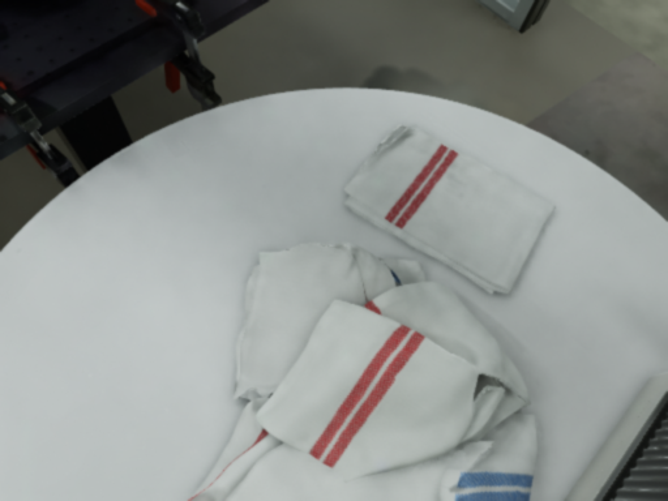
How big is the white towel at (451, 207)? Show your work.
Real size: about 22.4 cm
Edge pixels: (368, 158), (529, 253)
Size in the image = sqrt((529 - 368)^2 + (253 - 158)^2) = 187 px
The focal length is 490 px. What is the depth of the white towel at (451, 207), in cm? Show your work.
Distance = focal length * real size / size in the image = 490 * 22.4 / 187 = 58.7 cm
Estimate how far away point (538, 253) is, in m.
0.583
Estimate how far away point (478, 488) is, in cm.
39.1
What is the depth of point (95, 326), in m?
0.502
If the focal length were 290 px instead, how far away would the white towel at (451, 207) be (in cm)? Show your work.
Distance = focal length * real size / size in the image = 290 * 22.4 / 187 = 34.7 cm
